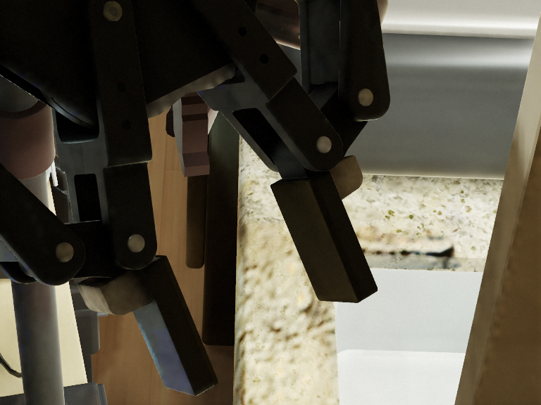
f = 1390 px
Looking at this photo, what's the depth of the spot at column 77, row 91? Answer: 34.2cm.
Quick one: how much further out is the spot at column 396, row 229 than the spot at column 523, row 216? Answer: 106.9cm.
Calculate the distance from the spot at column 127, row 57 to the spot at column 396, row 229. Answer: 105.0cm.
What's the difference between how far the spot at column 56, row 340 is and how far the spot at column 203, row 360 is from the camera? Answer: 61.4cm.
